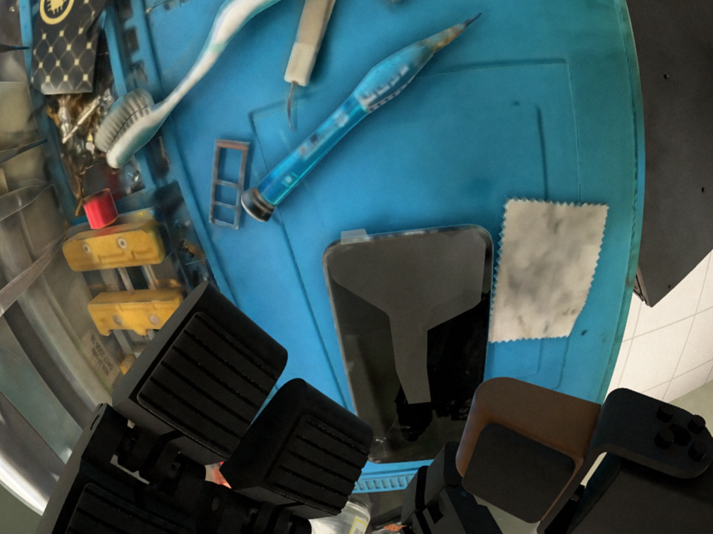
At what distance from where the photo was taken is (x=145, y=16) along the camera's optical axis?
0.104 m

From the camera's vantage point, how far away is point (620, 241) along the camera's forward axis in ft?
0.464

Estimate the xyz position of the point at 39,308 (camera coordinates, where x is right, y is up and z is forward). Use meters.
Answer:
(-0.151, -0.020, 0.115)

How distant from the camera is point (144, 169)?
0.434ft

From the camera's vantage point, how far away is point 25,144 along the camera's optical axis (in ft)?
0.371

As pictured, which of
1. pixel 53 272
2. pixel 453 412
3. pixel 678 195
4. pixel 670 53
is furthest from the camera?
pixel 678 195

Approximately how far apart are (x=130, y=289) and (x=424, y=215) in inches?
5.64

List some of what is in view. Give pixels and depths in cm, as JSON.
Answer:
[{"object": "blue precision screwdriver", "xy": [293, 166], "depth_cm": 12.3}, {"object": "greyish-white cleaning cloth", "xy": [561, 232], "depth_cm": 13.9}, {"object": "black mobile phone", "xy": [375, 360], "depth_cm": 16.7}]

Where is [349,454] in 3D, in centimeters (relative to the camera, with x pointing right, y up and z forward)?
(-0.2, -4.1, 6.8)

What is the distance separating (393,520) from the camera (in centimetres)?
26.5

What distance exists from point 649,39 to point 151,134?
0.637m

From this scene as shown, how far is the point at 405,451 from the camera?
0.201 meters

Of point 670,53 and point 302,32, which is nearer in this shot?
point 302,32

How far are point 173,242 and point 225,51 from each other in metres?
0.093

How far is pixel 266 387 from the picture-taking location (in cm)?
6.2

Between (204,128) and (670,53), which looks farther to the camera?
(670,53)

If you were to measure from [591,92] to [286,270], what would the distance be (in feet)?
0.528

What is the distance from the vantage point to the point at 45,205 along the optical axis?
12.9cm
